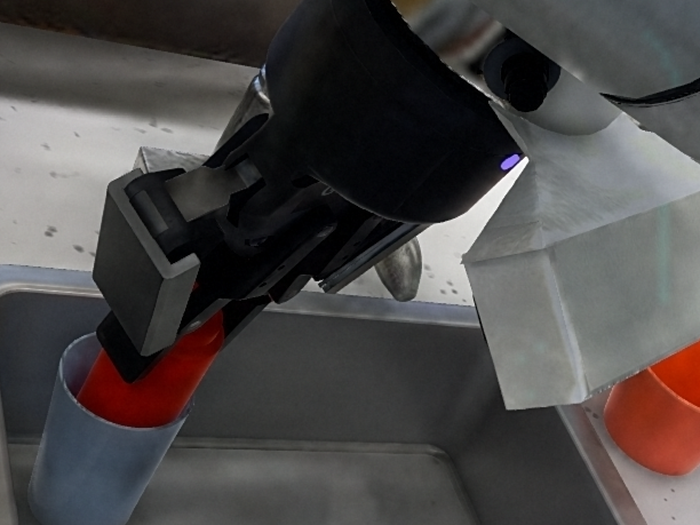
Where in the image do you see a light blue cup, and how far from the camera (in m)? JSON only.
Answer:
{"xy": [103, 488], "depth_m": 0.459}

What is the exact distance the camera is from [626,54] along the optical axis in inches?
7.51

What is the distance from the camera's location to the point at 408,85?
31.5 centimetres

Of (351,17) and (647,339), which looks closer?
(647,339)

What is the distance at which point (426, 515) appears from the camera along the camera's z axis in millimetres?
555

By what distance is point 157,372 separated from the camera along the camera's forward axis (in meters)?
0.430

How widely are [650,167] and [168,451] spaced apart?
0.889 feet

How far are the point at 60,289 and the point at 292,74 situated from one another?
0.174 meters

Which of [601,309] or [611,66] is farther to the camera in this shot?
[601,309]

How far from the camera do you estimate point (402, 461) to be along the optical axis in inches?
22.64

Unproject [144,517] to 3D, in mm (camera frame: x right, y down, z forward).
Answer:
(-78, 96, 498)

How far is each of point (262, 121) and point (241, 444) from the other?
0.677ft

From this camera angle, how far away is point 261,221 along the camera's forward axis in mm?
354

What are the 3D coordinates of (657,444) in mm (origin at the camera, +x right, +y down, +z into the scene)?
(122, 72, 513)

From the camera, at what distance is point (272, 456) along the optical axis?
54.8cm

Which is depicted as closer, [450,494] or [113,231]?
[113,231]

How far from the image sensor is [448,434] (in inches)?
22.96

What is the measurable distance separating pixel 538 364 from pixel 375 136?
0.261 feet
